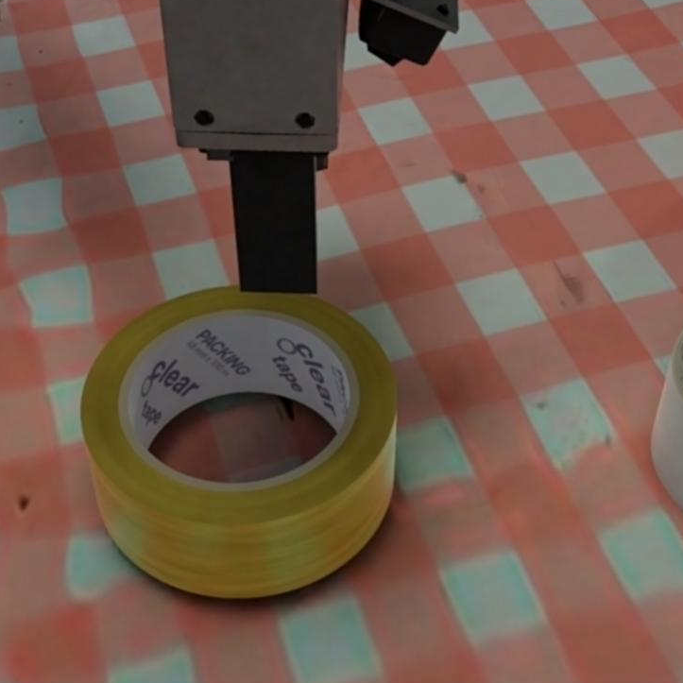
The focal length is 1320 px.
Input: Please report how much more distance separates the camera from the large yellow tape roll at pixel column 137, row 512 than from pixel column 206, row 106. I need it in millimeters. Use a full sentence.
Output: Depth-wise, the large yellow tape roll at pixel column 137, row 512 exceeds pixel column 206, row 106 by 89 millimeters.
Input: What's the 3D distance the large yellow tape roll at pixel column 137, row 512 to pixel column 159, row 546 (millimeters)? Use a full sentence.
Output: A string stretched from the large yellow tape roll at pixel column 137, row 512 to pixel column 159, row 546 would measure 16 millimeters.
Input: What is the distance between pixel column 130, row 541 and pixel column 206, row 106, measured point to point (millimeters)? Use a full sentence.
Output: The segment joining pixel column 130, row 541 and pixel column 206, row 106 has a length of 172 millimeters.
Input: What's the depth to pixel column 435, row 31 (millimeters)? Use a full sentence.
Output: The estimated depth of pixel column 435, row 31 from the camera is 395 millimeters.
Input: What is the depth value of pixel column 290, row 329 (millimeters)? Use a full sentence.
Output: From where the picture was taken, pixel column 290, row 329 is about 483 millimeters away.
